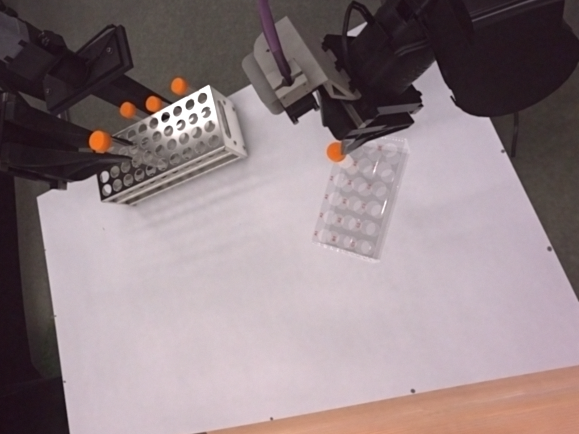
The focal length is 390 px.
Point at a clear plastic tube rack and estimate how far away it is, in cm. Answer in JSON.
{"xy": [355, 226], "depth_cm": 46.6}
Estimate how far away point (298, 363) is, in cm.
54.6
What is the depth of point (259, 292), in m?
0.585
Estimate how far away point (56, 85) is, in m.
0.819
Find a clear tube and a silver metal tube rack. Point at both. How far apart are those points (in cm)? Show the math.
Clear tube: at (122, 146), depth ~ 43.1 cm
Silver metal tube rack: at (178, 152), depth ~ 58.6 cm
Gap in the image plane ~ 3.4 cm
Depth gap = 58.6 - 43.1 = 15.5 cm
Straight-line distance = sqrt(gap in the image plane**2 + depth gap**2) = sqrt(3.4**2 + 15.5**2) = 15.9 cm
